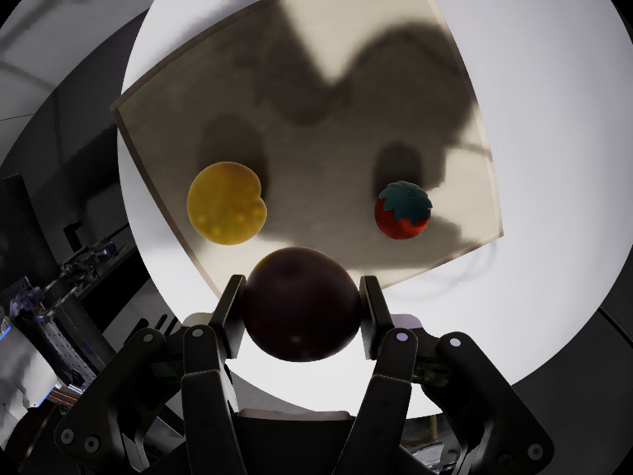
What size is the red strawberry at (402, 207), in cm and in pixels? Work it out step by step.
True span ≈ 4.3 cm
Opposite edges: (395, 239), (409, 183)
Span in pixels = √((409 − 395)² + (239 − 183)²) = 58 px
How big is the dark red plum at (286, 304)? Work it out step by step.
True span ≈ 4.9 cm
Opposite edges: (241, 304), (361, 304)
Span in pixels = 361 − 241 = 120 px
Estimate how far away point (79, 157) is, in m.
0.91
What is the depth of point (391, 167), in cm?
19.9
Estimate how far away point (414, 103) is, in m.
0.18
